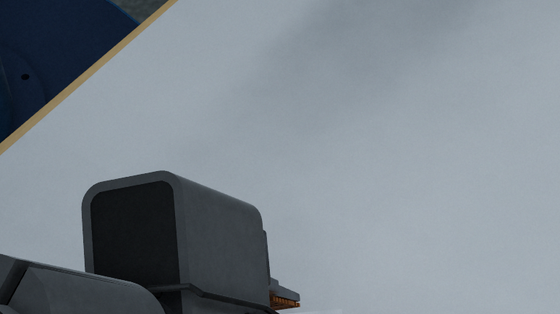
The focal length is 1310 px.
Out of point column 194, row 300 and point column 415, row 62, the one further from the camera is point column 415, row 62.
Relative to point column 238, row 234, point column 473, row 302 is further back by 32 cm.
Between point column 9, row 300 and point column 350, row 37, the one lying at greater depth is point column 350, row 37.
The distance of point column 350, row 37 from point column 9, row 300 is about 64 cm.
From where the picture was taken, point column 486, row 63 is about 103 cm away.
